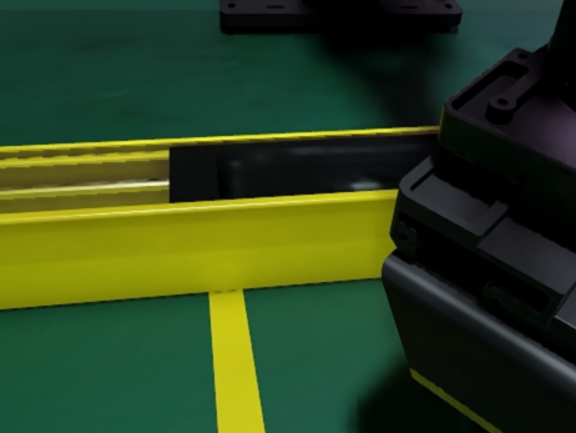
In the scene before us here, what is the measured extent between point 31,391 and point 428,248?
0.172 meters

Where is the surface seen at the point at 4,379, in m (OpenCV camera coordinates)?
(-0.111, 0.064, 0.246)

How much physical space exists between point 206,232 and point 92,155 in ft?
0.237

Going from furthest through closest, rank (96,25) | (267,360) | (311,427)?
(96,25) > (267,360) > (311,427)

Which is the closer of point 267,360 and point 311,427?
point 311,427

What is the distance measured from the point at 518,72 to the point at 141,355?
0.598 ft

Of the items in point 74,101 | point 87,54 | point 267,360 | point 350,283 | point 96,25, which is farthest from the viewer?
point 96,25

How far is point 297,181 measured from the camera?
27.2 centimetres

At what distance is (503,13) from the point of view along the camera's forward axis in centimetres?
56.5

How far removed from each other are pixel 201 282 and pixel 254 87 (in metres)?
0.201

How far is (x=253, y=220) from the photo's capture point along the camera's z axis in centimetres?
26.1

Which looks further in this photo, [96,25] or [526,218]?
[96,25]

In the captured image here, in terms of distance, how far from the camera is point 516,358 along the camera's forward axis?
0.444ft

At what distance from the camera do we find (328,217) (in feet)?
0.872

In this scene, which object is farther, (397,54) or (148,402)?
(397,54)

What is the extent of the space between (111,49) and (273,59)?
123 mm

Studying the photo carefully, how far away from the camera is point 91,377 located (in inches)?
9.75

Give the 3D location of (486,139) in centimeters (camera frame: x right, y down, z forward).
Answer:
(4.2, -1.6, 13.1)

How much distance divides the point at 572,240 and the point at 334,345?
14.8 cm

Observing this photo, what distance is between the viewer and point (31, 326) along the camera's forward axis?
0.878 ft

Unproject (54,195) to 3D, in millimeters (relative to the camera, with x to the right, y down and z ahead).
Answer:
(-111, -10, 300)

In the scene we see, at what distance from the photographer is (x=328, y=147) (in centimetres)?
29.4

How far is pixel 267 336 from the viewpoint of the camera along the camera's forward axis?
266 mm
